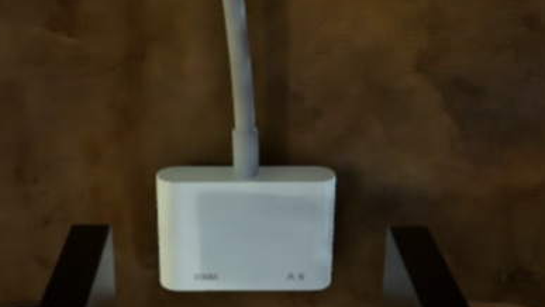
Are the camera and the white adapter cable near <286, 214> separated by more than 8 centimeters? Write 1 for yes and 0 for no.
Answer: 1
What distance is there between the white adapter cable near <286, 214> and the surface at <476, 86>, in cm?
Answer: 4.7 centimeters
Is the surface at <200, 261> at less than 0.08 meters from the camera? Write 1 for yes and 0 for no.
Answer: 0
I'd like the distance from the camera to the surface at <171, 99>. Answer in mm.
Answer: 200 millimeters
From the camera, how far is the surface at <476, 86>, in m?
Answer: 0.195 meters
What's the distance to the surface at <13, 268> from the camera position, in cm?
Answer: 20.4 centimeters
